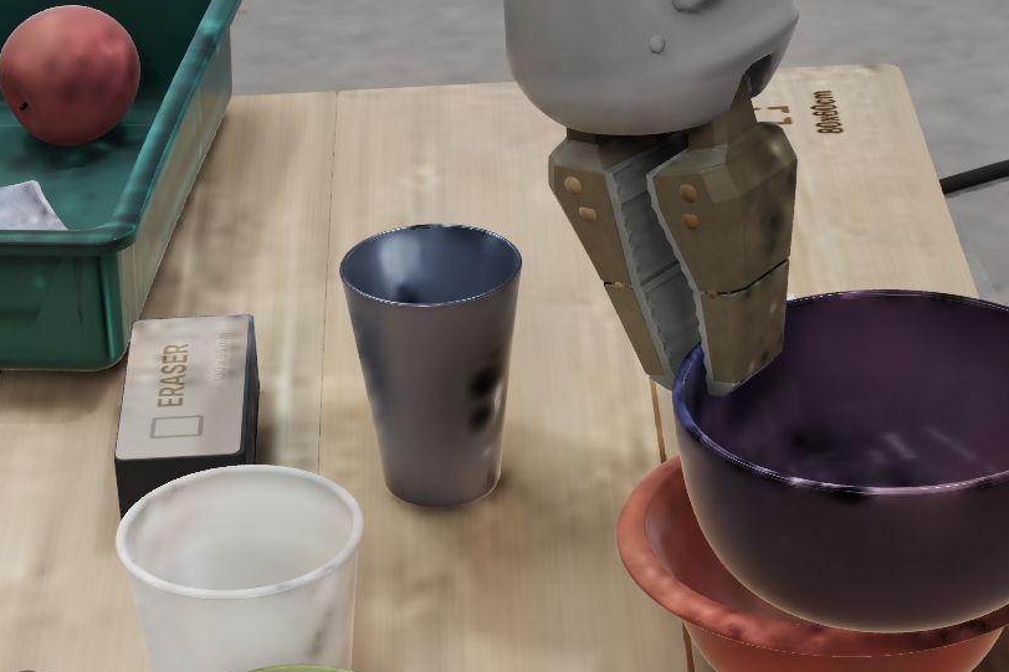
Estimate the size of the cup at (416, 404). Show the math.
Actual span: about 11.8 cm
Edges: (406, 503), (435, 223)
Span in pixels = sqrt((435 - 406)^2 + (503 - 223)^2) = 281 px
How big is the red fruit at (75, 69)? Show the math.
Actual span: about 7.4 cm
Edges: (12, 112), (129, 34)
Span in pixels = sqrt((129 - 12)^2 + (112 - 34)^2) = 141 px
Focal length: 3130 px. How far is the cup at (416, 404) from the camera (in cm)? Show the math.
Depth = focal length * actual span / span in pixels = 3130 * 11.8 / 281 = 131.4 cm
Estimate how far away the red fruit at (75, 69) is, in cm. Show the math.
Depth = focal length * actual span / span in pixels = 3130 * 7.4 / 141 = 164.3 cm
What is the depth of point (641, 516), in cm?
117.8
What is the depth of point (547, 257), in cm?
151.1
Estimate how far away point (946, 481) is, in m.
1.103
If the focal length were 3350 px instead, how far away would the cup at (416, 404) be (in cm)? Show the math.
Depth = focal length * actual span / span in pixels = 3350 * 11.8 / 281 = 140.7 cm
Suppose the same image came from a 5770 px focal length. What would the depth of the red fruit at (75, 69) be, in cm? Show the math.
Depth = focal length * actual span / span in pixels = 5770 * 7.4 / 141 = 302.8 cm
